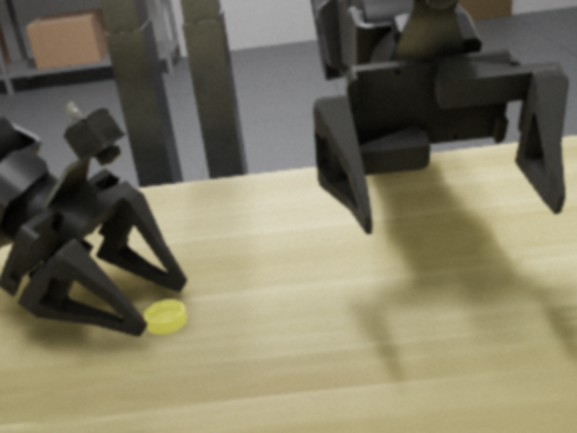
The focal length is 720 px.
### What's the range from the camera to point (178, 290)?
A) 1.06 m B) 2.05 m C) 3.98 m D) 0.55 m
D

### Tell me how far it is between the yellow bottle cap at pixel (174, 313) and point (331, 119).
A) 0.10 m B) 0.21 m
B

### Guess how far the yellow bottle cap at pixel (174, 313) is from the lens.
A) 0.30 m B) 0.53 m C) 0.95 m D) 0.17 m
B

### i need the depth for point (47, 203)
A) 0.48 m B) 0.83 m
A

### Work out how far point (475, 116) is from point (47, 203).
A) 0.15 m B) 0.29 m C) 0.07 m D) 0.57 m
B

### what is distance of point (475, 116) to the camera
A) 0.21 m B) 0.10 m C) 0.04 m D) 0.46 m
D

